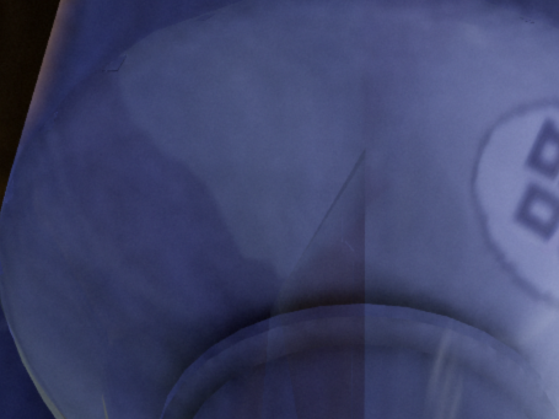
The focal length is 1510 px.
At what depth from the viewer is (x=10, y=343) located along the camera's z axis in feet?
0.722

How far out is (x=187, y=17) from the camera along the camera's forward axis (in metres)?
0.146

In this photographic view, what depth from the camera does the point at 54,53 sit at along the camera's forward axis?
0.551ft

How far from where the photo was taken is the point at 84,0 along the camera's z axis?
6.62 inches

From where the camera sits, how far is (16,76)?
0.331 meters

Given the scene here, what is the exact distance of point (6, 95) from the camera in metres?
0.335
